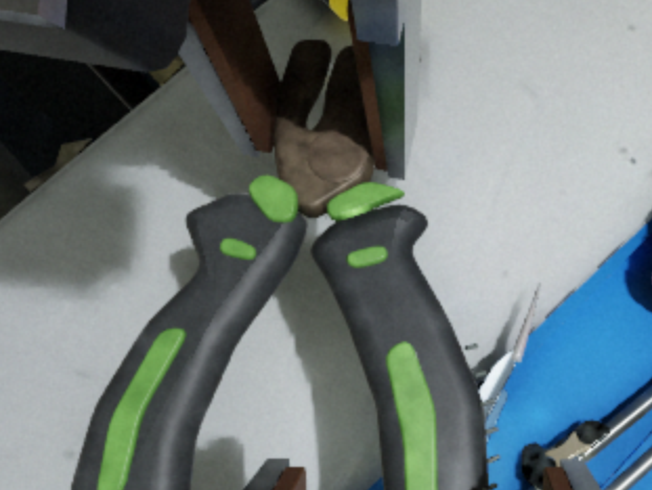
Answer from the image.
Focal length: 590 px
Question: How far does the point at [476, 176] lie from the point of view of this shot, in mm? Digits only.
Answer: 188

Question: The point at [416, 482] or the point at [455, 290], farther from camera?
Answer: point at [455, 290]

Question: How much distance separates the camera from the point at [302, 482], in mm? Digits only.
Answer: 95

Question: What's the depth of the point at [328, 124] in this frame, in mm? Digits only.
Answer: 136

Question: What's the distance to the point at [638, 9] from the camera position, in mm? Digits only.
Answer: 197

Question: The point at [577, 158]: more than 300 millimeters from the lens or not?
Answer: no

